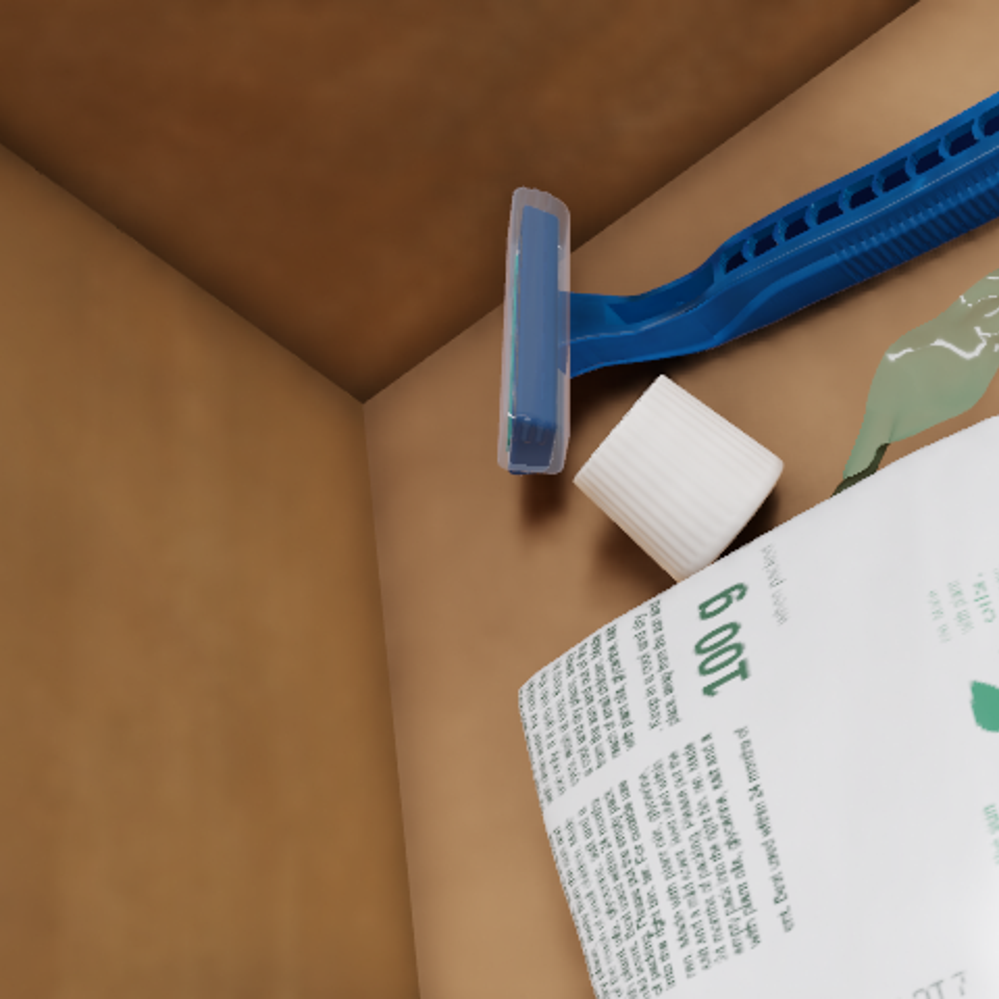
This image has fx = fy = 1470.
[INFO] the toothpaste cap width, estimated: 0.7 inches
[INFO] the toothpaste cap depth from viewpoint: 6.1 inches
